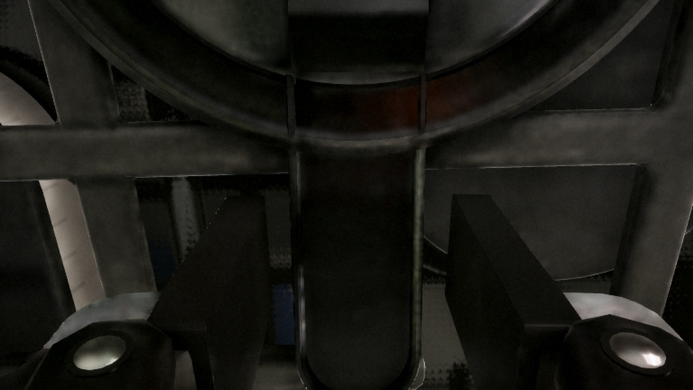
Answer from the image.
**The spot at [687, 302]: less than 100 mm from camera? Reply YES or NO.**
NO.

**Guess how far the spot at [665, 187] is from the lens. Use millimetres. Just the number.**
85

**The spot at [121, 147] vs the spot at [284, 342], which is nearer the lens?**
spot at [121, 147]

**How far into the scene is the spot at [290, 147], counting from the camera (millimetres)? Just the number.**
75

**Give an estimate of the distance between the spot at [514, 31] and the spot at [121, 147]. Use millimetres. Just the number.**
67

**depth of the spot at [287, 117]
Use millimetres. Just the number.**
76

